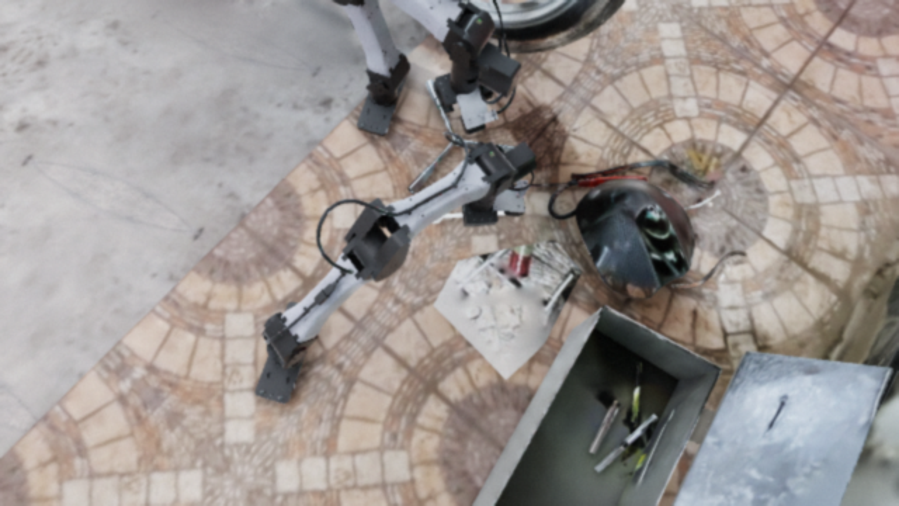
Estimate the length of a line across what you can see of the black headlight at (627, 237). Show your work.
True span ≈ 26.3 cm
Opposite edges: (620, 294), (636, 178)
Span in the image = sqrt((636 - 620)^2 + (294 - 178)^2) = 117 px
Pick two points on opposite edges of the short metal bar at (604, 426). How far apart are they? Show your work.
True span ≈ 10.9 cm
Opposite edges: (591, 453), (617, 402)
Span in the image = sqrt((617 - 591)^2 + (453 - 402)^2) = 57 px
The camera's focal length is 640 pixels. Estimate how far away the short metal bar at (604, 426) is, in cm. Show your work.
Depth = focal length * true span / span in the image = 640 * 10.9 / 57 = 122.4 cm
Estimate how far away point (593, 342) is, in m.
1.26
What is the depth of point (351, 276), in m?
1.09
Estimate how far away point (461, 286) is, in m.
1.38
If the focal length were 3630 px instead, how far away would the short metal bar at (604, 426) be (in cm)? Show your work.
Depth = focal length * true span / span in the image = 3630 * 10.9 / 57 = 694.2 cm
